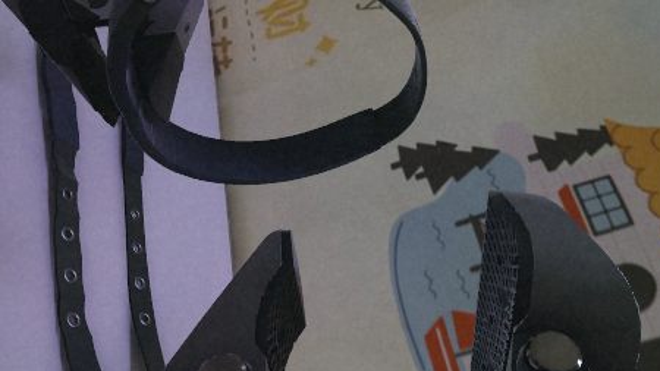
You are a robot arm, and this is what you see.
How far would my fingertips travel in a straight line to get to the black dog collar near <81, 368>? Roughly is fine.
~25 cm.
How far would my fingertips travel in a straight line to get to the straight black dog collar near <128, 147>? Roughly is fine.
~34 cm.
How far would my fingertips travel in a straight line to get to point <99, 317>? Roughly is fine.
~27 cm.
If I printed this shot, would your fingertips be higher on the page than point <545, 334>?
Yes.
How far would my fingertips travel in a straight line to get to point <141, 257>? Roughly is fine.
~31 cm.
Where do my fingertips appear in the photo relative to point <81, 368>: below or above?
Above.
